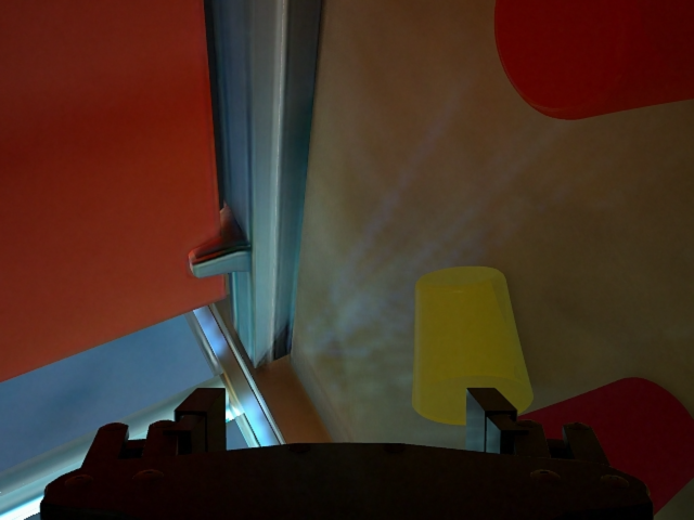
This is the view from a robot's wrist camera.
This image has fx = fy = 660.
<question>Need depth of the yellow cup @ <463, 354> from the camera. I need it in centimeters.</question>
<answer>37.8</answer>
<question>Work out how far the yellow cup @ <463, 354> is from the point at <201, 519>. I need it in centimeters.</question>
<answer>30.6</answer>
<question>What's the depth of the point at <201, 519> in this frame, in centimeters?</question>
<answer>8.5</answer>
